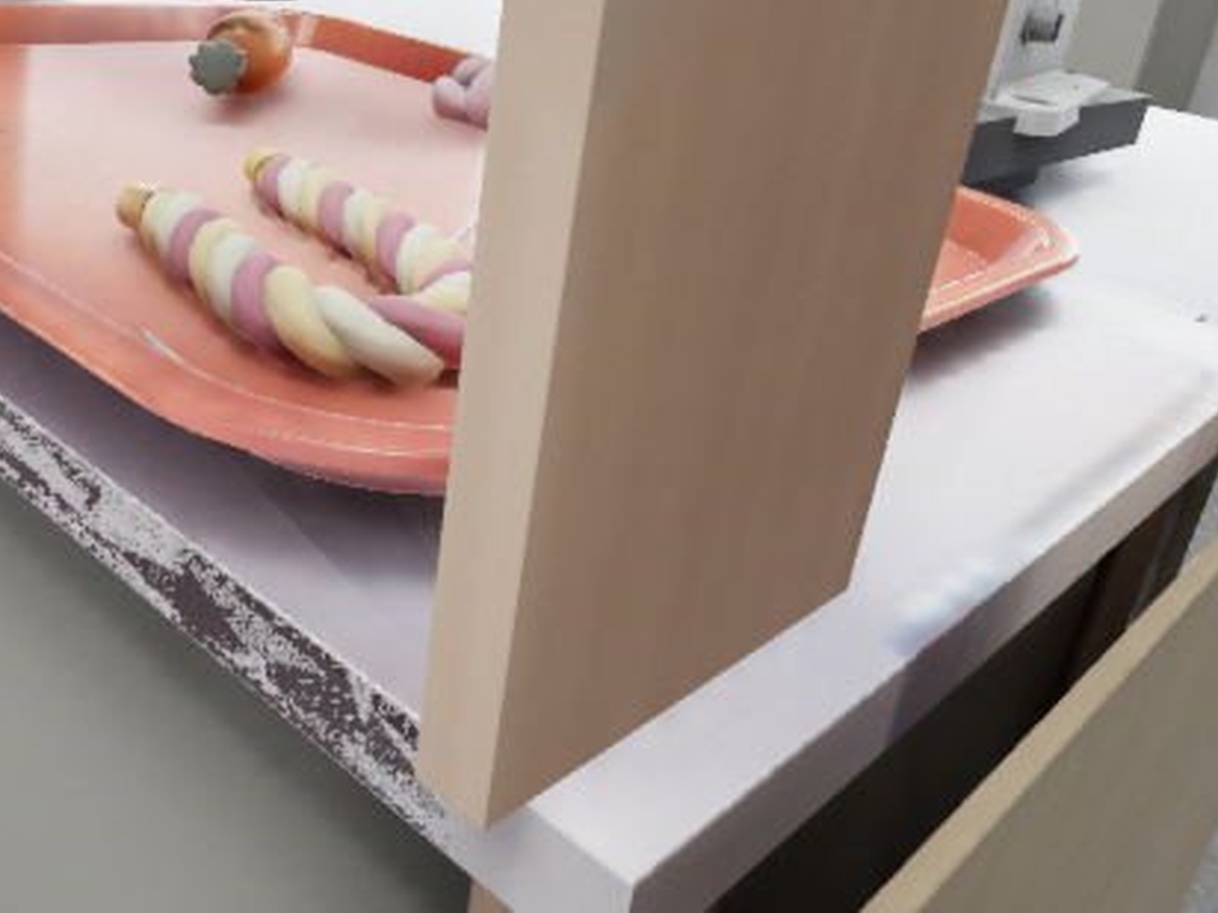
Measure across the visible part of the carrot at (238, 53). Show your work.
Physical size ≈ 2.9 cm
Endpoints: (209, 32), (277, 80)
Apparent size = sqrt((277 - 209)^2 + (80 - 32)^2) = 83 px
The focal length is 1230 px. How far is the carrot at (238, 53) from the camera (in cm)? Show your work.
Depth = focal length * physical size / apparent size = 1230 * 2.9 / 83 = 43.0 cm
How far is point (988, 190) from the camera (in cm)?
50.5
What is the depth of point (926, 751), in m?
0.284
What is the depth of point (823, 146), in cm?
14.2
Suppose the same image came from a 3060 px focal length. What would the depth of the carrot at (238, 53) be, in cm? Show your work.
Depth = focal length * physical size / apparent size = 3060 * 2.9 / 83 = 106.9 cm
